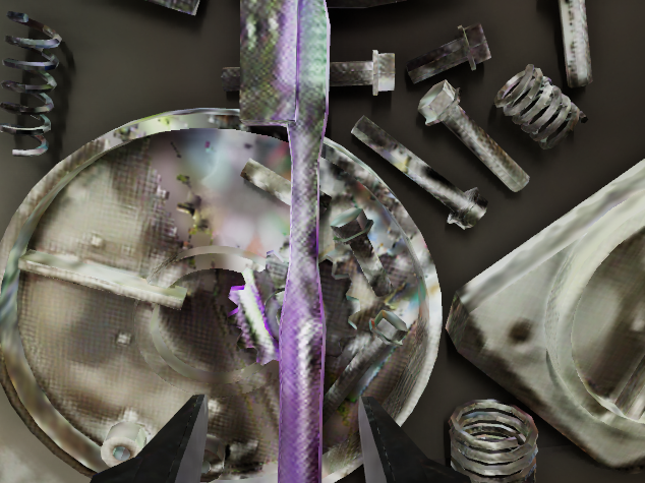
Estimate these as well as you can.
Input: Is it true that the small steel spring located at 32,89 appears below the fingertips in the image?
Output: no
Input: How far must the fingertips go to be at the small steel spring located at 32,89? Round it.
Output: 9 cm
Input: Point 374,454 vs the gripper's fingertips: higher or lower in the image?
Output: lower
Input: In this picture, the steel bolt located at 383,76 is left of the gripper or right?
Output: right
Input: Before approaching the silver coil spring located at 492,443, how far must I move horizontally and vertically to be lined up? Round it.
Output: right 5 cm, then down 3 cm
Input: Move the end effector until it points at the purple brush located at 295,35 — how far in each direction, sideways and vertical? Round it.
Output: right 0 cm, then up 7 cm
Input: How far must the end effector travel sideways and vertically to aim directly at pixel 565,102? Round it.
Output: right 6 cm, then up 6 cm
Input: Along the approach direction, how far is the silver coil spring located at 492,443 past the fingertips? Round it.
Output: 2 cm
